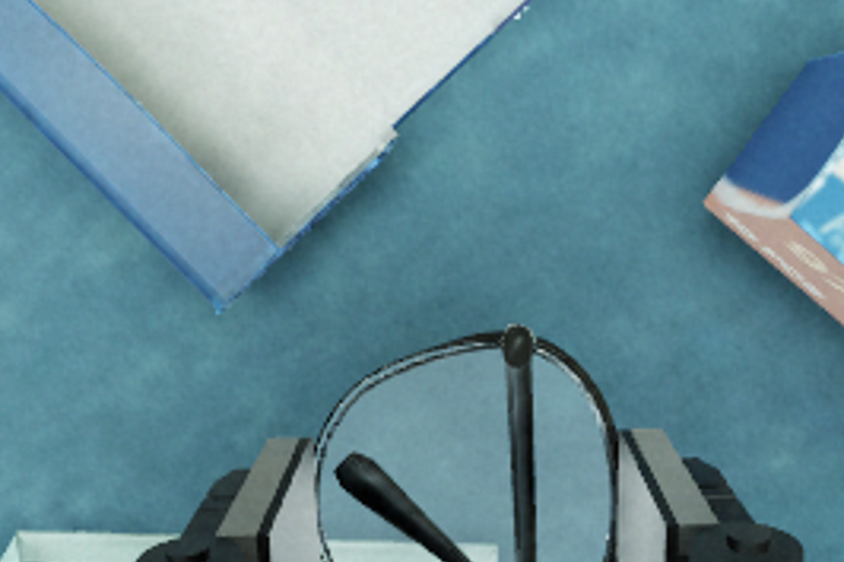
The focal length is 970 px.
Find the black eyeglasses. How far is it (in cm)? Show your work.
Position in the image: (474, 446)
Edge pixels: (318, 517), (618, 517)
Apparent size = 618 - 318 = 300 px
Actual size ≈ 4.8 cm
Depth = focal length · actual size / apparent size = 970 · 4.8 / 300 = 15.5 cm
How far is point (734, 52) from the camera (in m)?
0.230
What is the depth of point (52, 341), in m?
0.242
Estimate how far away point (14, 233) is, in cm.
23.5
